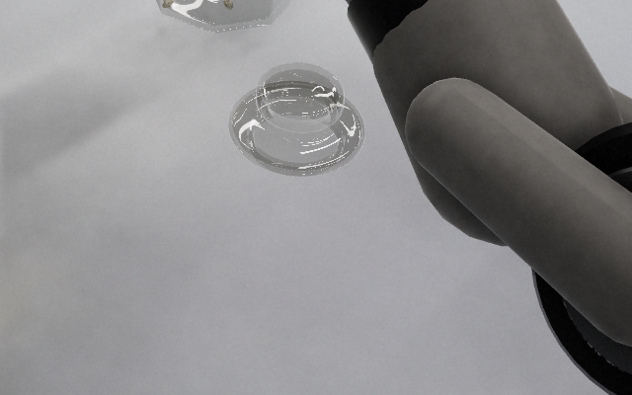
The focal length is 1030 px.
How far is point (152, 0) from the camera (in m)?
0.861
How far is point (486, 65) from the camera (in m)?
0.324
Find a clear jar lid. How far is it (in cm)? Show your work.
Position in the image: (289, 131)
Edges: (257, 84), (341, 167)
Span in pixels = sqrt((341 - 257)**2 + (167 - 84)**2) = 118 px
Real span ~ 8.1 cm
Distance from the camera = focal length * real span / span in pixels = 1030 * 8.1 / 118 = 70.7 cm
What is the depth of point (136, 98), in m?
0.770
